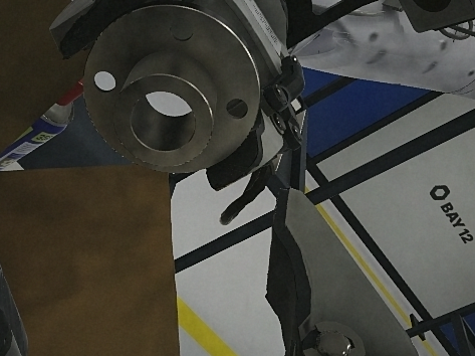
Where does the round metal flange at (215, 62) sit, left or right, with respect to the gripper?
Right.

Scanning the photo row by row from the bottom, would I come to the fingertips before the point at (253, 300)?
No.

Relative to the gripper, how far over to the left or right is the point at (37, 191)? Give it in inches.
Around 3.9 in to the left.

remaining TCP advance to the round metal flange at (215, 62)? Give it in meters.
Approx. 0.061 m.

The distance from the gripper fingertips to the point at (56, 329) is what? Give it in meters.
Around 0.217 m, I'd say.

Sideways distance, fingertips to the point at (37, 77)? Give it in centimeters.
Roughly 9.6 cm to the left for the point at (37, 77).

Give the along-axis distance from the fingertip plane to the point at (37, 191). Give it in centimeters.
18.6 cm from the fingertips.

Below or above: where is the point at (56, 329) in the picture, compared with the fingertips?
In the picture, the point at (56, 329) is below the fingertips.

